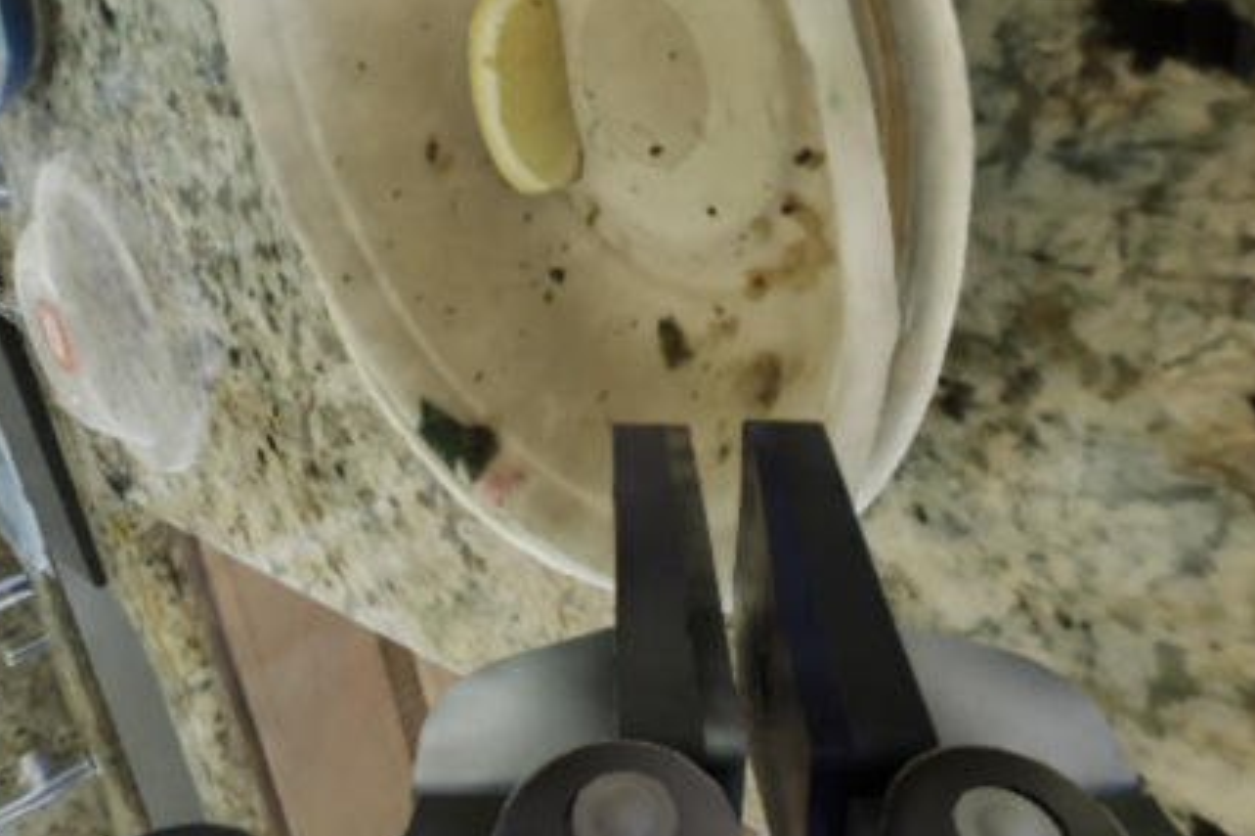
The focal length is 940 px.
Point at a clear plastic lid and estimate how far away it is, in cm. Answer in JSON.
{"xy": [95, 347], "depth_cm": 54.8}
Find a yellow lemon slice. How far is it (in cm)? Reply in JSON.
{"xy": [526, 68], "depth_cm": 23.3}
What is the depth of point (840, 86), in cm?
10.6
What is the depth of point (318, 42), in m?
0.250
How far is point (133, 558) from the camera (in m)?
0.784
